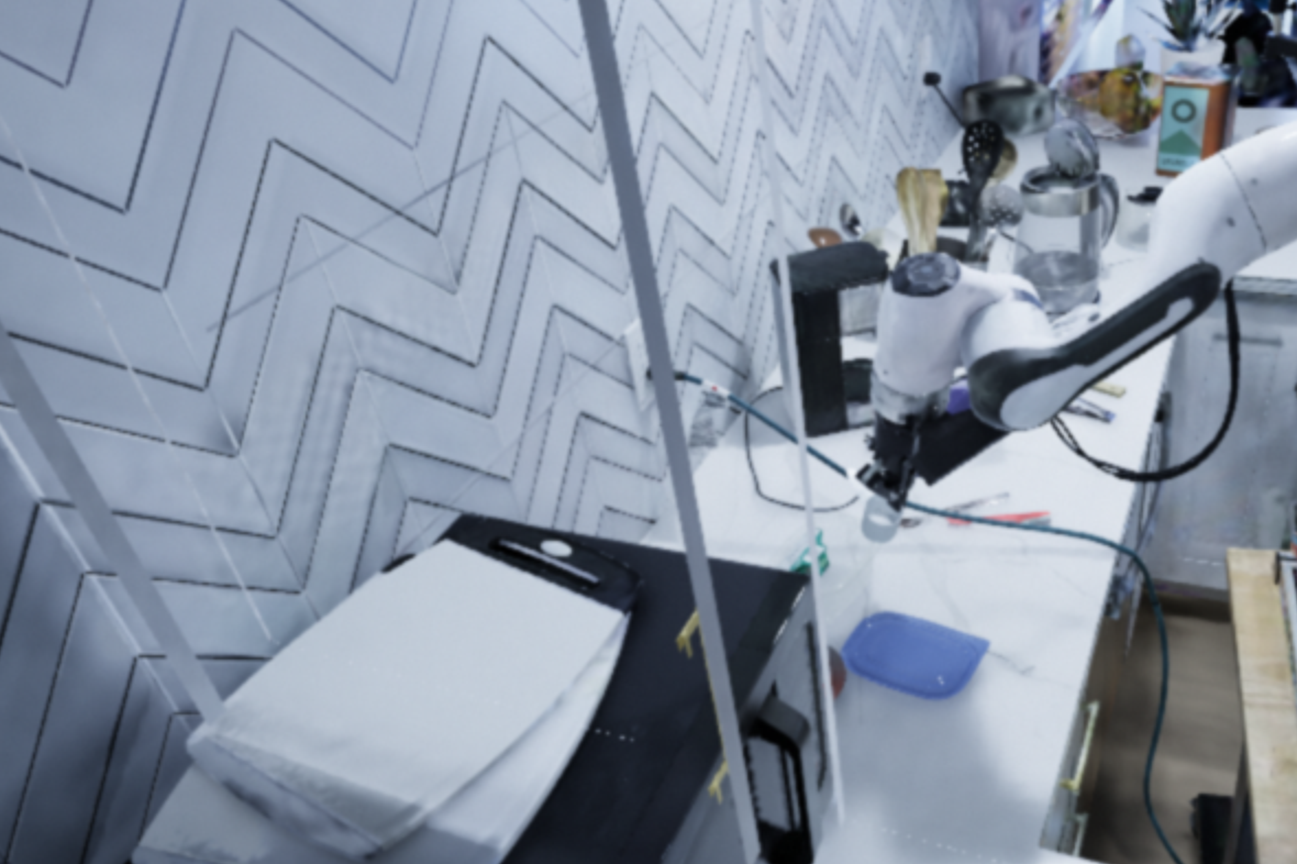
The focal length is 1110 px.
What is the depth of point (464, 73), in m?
1.084
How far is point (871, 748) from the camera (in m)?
1.234
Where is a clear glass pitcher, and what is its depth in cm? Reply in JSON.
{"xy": [1065, 273], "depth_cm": 191.4}
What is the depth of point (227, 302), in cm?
87.2
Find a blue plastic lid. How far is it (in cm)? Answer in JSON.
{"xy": [902, 649], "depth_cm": 134.2}
